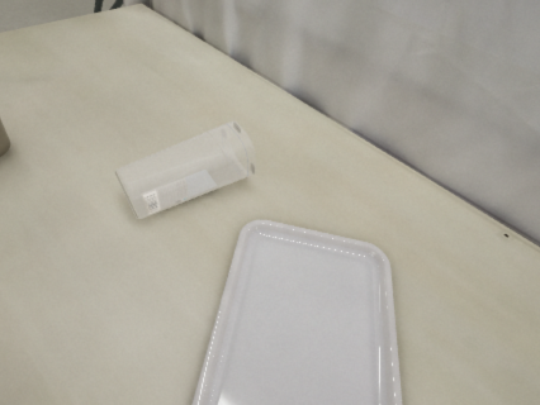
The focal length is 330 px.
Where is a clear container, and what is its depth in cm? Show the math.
Pixel: (174, 177)
Edge pixels: (125, 196), (252, 143)
Size in the image = √((252 - 125)² + (196 - 143)²) = 138 px
Physical size ≈ 16.7 cm
Depth = focal length × physical size / size in the image = 330 × 16.7 / 138 = 39.9 cm
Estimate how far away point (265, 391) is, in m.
0.317
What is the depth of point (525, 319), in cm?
40.3
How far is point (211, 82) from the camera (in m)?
0.656
